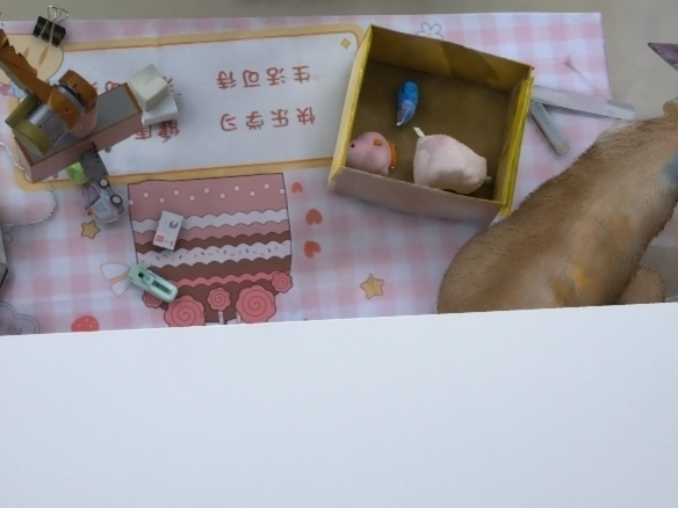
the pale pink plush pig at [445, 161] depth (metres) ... 2.04
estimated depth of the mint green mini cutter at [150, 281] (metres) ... 2.00
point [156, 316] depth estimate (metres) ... 2.01
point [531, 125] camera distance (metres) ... 2.16
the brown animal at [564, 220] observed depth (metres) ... 2.02
